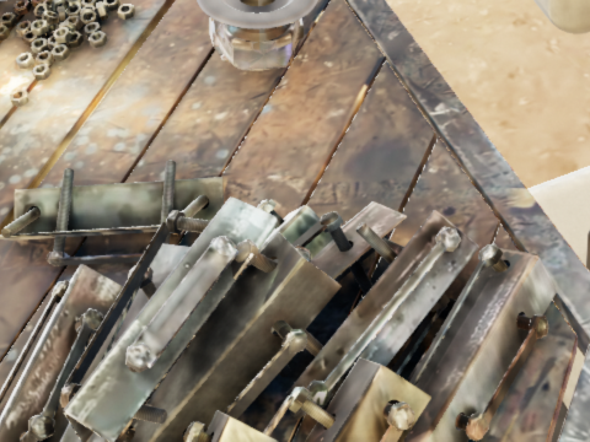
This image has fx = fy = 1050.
Measure the metal hardware located at x=58, y=257 to pixel x=162, y=236, straight line. (Unit: centimeters)
13.2
Depth of the steel bracket located at x=82, y=407 from the viewer? (Unit: centimeters)
50.9
Along the viewing direction, how far away is the metal hardware located at x=58, y=257? (Unit: centimeters)
69.7
For this image, determine the depth of pixel x=171, y=178. (Unit: centimeters)
70.7
Pixel x=508, y=145 from pixel x=90, y=77, distance? (Unit: centimeters)
88.6
does pixel x=90, y=77 sit closer to the lens than pixel x=162, y=236 does
True or false?
False.
What's the distance from my viewpoint to pixel x=177, y=171? (Unit: centimeters)
74.8
How far away does pixel x=304, y=352 sit from the point where this was shot? (Unit: centimeters)
63.1
